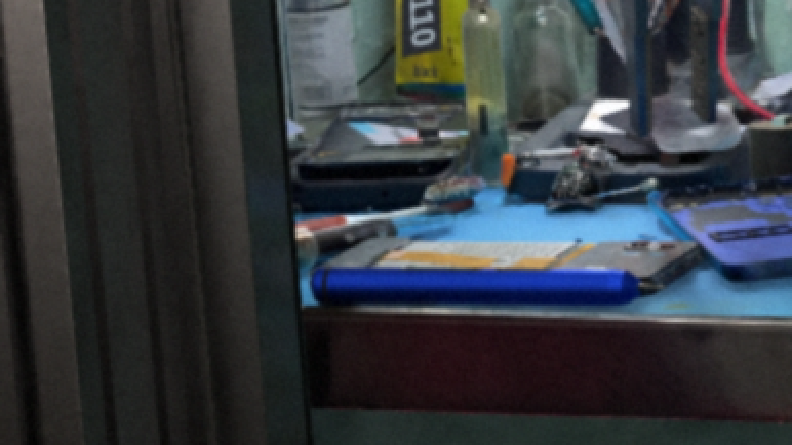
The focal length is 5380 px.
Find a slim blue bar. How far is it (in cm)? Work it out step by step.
Pixel: (612, 286)
Edge pixels: (311, 286), (664, 286)
Apparent size = 664 − 311 = 353 px
Actual size ≈ 16.1 cm
Distance from the camera = focal length × actual size / apparent size = 5380 × 16.1 / 353 = 245.4 cm
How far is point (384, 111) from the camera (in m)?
2.718
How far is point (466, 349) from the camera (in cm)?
236.6
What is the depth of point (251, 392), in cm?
186.9
